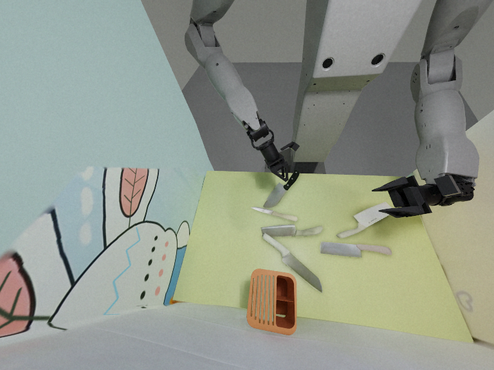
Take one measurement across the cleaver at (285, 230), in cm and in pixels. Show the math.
Physical size: about 26.6 cm
Opposite edges: (261, 231), (322, 229)
Apparent size = sqrt((322 - 261)^2 + (231 - 229)^2) = 61 px
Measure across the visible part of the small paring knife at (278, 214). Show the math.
Physical size: about 22.6 cm
Opposite edges: (251, 207), (297, 219)
Apparent size = sqrt((297 - 251)^2 + (219 - 207)^2) = 48 px
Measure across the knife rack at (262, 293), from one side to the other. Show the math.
Physical size: about 13.5 cm
Opposite edges: (248, 298), (296, 304)
Apparent size = sqrt((296 - 248)^2 + (304 - 298)^2) = 48 px
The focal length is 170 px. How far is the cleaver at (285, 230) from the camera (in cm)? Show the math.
Depth = focal length * physical size / apparent size = 170 * 26.6 / 61 = 74.1 cm
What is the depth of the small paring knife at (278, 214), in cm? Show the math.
Depth = focal length * physical size / apparent size = 170 * 22.6 / 48 = 80.0 cm
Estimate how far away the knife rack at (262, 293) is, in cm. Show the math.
Depth = focal length * physical size / apparent size = 170 * 13.5 / 48 = 47.8 cm
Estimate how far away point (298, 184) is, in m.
0.869
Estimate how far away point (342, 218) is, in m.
0.758
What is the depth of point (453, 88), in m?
0.515
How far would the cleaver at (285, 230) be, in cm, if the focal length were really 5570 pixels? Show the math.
Depth = focal length * physical size / apparent size = 5570 * 26.6 / 61 = 2428.9 cm
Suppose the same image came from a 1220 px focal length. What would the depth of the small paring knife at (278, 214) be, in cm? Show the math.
Depth = focal length * physical size / apparent size = 1220 * 22.6 / 48 = 574.4 cm
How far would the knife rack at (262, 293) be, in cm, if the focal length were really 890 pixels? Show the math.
Depth = focal length * physical size / apparent size = 890 * 13.5 / 48 = 250.3 cm
